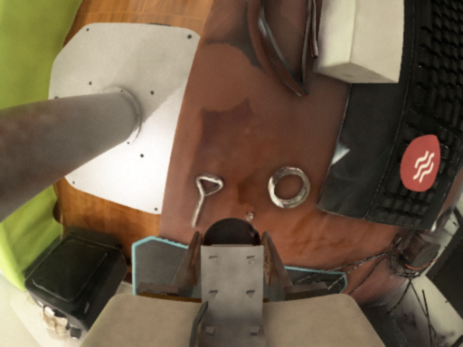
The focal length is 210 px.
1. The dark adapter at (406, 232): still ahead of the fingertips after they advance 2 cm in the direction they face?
Yes.
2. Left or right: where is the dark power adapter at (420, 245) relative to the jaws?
Right.
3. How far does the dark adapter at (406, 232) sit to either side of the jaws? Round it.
27 cm to the right.
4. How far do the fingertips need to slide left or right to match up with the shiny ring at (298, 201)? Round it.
7 cm to the right.
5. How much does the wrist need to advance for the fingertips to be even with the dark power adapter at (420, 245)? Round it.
4 cm.
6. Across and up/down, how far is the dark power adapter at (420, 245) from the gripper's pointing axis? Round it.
32 cm to the right, 6 cm down.
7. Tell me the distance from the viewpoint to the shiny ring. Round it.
22 cm.
